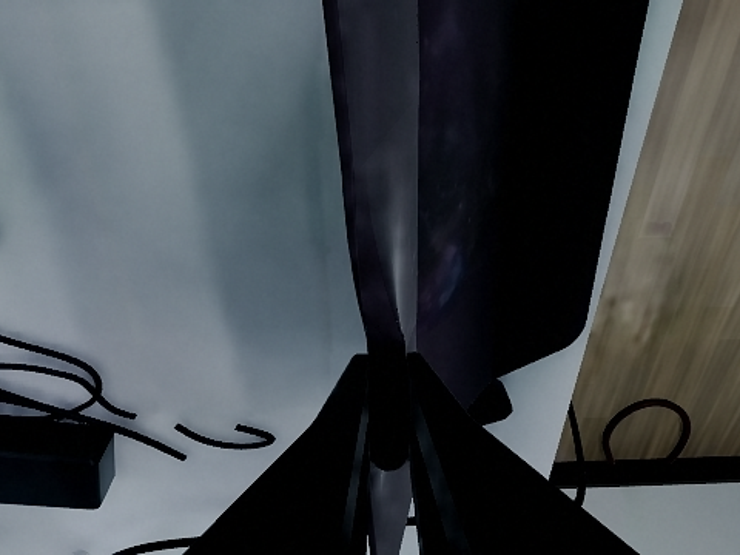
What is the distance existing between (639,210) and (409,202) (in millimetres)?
1132

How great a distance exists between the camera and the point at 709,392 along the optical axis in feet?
4.67

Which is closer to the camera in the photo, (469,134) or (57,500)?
(469,134)

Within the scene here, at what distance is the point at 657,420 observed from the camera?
1484mm

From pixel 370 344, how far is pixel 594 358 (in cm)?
139.4

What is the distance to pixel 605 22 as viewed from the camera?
20.8 centimetres

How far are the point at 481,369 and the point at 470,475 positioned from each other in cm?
21.5

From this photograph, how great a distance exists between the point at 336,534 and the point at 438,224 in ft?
0.48

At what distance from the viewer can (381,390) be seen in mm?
106

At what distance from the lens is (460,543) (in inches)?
2.26

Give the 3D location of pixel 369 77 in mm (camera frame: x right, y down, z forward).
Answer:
(0, -40, 102)

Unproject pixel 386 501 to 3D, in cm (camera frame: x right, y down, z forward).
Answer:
(0.6, 7.8, 17.6)

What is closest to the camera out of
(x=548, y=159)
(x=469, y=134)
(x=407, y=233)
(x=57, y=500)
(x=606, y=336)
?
(x=407, y=233)

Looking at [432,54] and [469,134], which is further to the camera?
[469,134]

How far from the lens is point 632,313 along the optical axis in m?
1.27

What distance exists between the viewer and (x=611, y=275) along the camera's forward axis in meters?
1.21

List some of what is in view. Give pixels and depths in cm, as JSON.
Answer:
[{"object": "black cord", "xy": [575, 429], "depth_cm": 45.6}]

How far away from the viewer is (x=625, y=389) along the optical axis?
1.41 m
